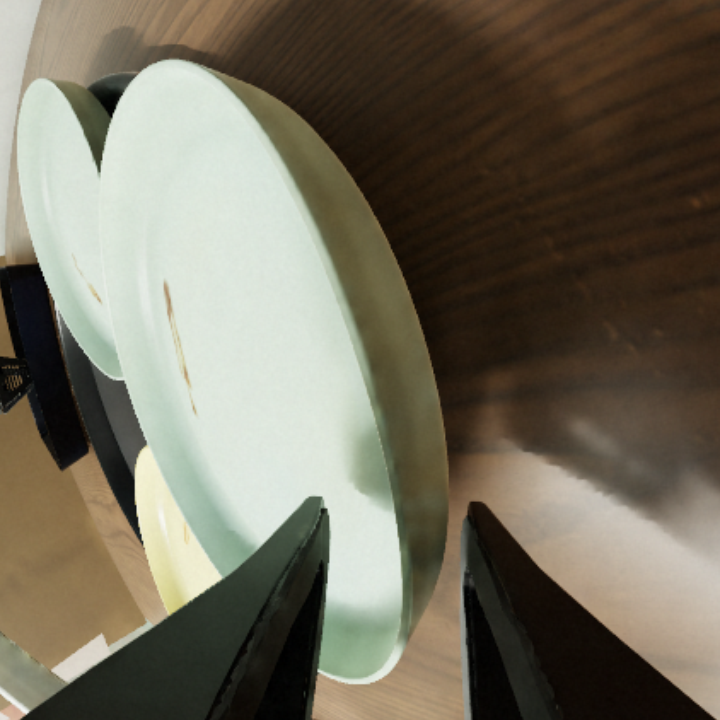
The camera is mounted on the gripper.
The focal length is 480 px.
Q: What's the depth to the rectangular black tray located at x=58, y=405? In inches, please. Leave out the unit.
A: 19.9
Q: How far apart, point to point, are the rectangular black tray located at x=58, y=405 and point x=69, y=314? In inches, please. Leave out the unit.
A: 10.4
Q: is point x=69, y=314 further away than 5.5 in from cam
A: Yes.
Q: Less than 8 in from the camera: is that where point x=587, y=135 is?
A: Yes.
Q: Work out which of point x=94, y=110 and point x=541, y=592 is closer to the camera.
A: point x=541, y=592
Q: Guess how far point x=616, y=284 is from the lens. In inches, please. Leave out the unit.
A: 3.4
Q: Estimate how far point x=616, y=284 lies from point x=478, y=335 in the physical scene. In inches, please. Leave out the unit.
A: 1.4
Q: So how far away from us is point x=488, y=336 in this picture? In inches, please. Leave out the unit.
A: 4.4
